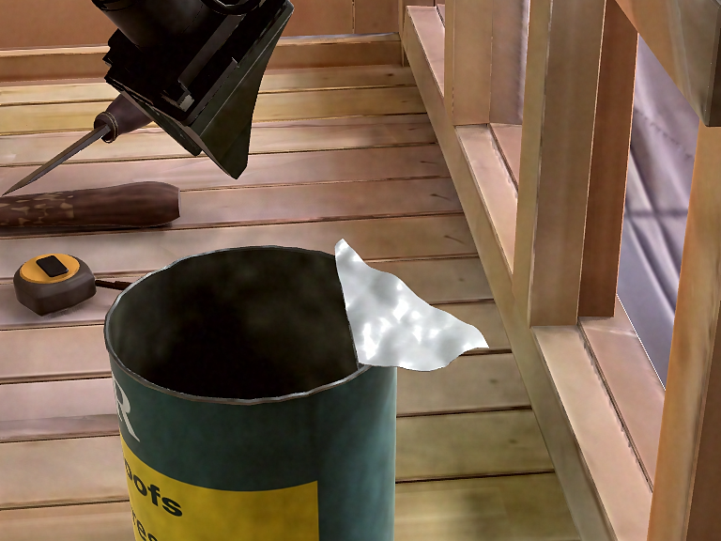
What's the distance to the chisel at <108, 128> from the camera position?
127.8 centimetres
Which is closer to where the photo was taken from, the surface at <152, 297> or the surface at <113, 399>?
the surface at <152, 297>
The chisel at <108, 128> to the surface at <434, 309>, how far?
53.4 centimetres
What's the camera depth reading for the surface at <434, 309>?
84.1 centimetres
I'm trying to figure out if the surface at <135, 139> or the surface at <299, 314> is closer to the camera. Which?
the surface at <299, 314>
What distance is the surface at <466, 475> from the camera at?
103.0 centimetres
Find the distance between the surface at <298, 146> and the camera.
151.3 centimetres
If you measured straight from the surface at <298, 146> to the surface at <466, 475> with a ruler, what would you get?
57.4 centimetres
